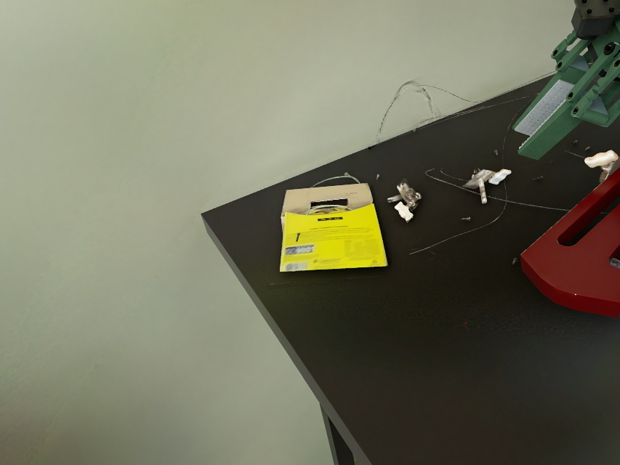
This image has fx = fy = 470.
[request] Determine whether the tuning peg at (480, 175) is positioned farther from the camera than the spot at (54, 365). True or false?
[reply] False
[request] The acoustic guitar at (578, 269) vs the yellow string packet at (352, 224), which is nearer the lens?
[reply] The acoustic guitar
[request] Find the real distance, not the image one, between the tuning peg at (480, 175) and the acoustic guitar at (578, 269). A rough figure will do.
[reply] 19 centimetres
[request] Compute the norm of the vector from the spot at (99, 13) to the yellow string packet at (352, 224). A rough figure will do.
[reply] 33 centimetres
[request] Of the two, the spot at (428, 398) and the spot at (384, 316), which is closest to the camera?
[reply] The spot at (428, 398)
